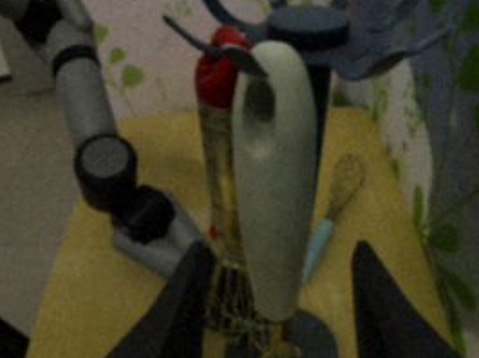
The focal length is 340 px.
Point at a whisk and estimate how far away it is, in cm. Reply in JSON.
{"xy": [277, 205], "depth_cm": 10.0}
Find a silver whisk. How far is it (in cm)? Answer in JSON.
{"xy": [214, 122], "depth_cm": 11.0}
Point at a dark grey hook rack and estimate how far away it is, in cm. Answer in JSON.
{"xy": [337, 37], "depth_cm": 9.8}
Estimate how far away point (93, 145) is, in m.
0.296
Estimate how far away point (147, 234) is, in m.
0.306
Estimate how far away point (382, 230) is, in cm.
52.2
